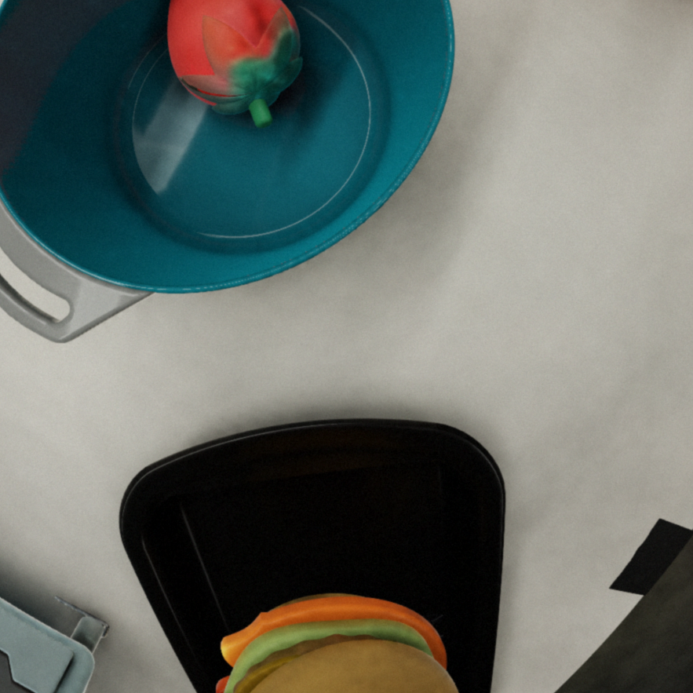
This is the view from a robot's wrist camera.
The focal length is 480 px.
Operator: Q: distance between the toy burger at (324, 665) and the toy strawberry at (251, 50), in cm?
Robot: about 16.6cm
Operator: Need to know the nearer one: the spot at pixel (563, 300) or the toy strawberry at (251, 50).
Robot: the toy strawberry at (251, 50)
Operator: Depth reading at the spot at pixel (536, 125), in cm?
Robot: about 16.3cm
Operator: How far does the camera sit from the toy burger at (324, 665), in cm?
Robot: about 9.9cm
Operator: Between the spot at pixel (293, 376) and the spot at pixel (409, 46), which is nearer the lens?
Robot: the spot at pixel (409, 46)
